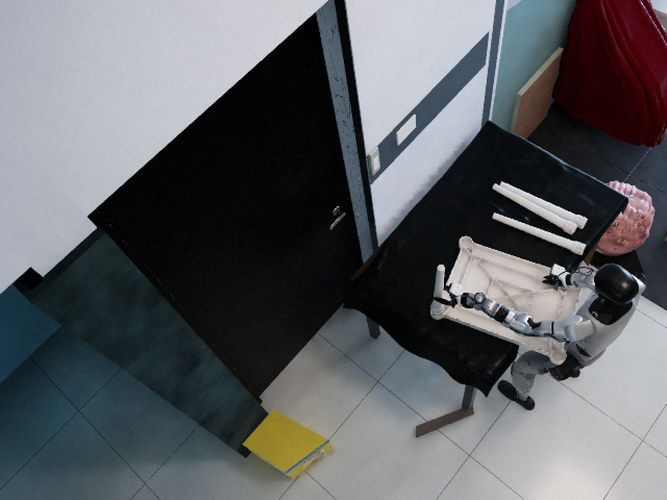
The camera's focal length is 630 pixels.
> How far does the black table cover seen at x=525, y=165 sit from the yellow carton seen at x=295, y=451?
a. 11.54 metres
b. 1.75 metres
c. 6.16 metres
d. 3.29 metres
b.
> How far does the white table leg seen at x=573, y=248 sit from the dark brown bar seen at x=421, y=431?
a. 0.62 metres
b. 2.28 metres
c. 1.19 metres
c.
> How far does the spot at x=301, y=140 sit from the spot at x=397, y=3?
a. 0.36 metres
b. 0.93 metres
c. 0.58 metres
c.
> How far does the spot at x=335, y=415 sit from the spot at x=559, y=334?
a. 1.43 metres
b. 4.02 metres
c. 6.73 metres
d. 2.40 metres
a.
